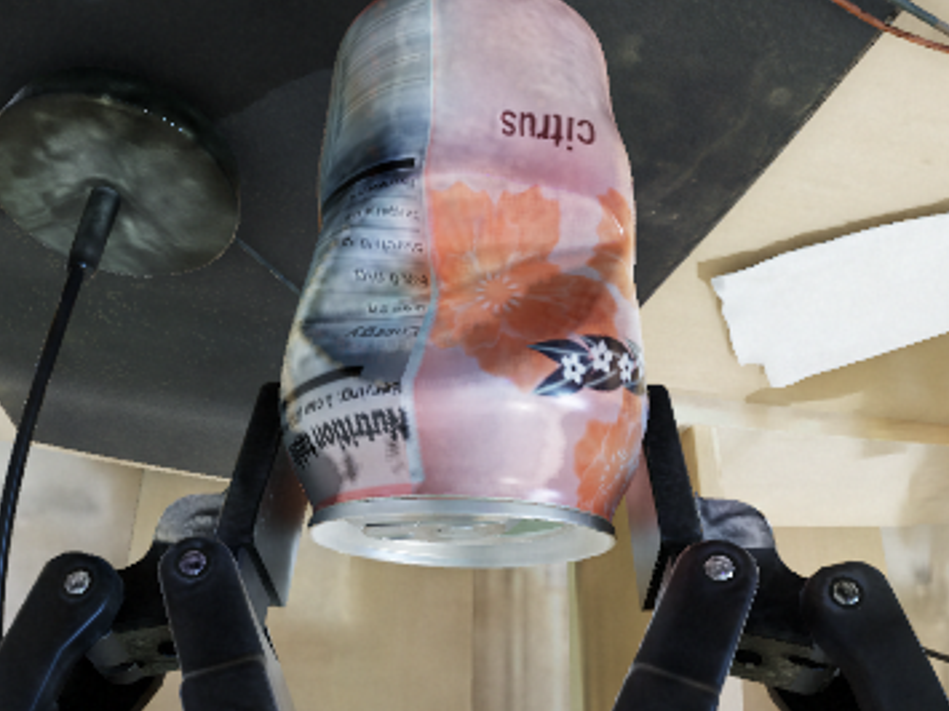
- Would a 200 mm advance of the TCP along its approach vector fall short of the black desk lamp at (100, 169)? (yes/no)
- No
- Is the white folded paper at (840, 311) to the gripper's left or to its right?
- Right
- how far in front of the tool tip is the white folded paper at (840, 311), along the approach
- 22.1 cm
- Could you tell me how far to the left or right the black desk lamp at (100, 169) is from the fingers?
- 15.8 cm to the left
